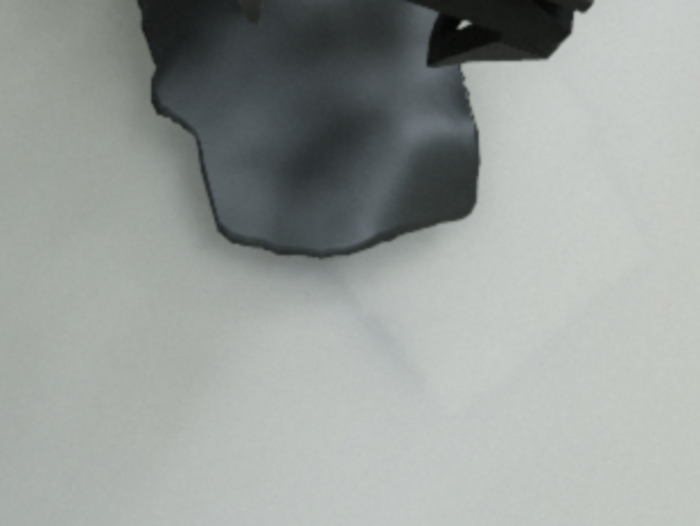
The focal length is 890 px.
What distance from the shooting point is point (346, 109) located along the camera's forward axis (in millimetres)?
367

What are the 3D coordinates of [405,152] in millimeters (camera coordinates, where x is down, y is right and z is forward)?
(-45, 24, 370)

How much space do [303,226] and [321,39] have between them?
2.98 inches

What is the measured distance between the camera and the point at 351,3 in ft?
1.239

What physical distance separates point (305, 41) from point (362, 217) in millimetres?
71

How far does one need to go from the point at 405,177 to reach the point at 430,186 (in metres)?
0.012

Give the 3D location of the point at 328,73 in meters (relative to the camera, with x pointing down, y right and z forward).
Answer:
(-0.075, -0.006, 0.368)

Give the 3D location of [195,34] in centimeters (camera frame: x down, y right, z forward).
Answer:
(-8.2, -5.3, 35.1)

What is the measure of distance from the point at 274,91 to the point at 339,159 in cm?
3.4

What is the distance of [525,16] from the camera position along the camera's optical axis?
0.265 meters

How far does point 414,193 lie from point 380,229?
0.022 m

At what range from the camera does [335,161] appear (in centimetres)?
36.1

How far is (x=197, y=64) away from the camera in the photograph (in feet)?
1.147

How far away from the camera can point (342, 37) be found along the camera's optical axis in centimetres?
37.3

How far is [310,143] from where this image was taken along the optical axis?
360 mm

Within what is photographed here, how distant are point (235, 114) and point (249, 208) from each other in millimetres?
35

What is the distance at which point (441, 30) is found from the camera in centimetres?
33.6

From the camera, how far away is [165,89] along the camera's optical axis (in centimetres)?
34.5
